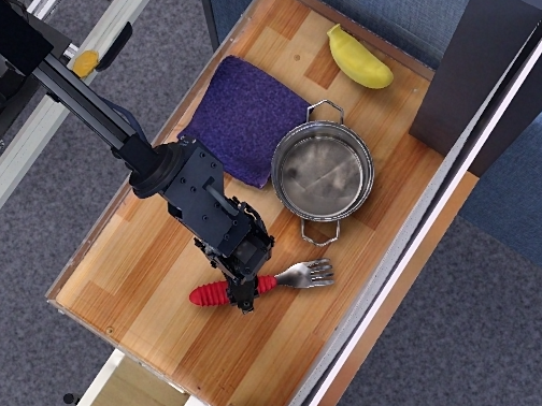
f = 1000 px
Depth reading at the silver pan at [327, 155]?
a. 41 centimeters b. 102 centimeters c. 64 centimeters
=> b.
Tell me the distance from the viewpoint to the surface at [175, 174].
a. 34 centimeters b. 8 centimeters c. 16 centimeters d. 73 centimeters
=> d.
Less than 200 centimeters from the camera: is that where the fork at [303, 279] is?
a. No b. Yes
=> b.
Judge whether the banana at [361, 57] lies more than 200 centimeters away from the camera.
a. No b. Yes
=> a.
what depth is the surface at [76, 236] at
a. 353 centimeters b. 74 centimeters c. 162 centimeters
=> c.
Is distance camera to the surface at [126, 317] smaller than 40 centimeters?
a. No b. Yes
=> a.
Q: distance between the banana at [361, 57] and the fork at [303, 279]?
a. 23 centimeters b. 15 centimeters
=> a.
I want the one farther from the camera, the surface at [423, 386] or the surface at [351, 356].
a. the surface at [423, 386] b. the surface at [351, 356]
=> a.
